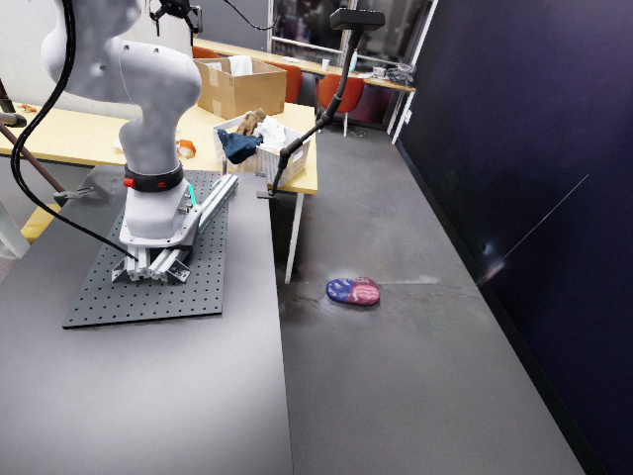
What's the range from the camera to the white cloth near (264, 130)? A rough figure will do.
1.2 m.

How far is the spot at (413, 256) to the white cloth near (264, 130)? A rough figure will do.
1.5 m.

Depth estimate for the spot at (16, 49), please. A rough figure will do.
1.2 m.

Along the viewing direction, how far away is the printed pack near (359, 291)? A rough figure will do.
1.7 m.

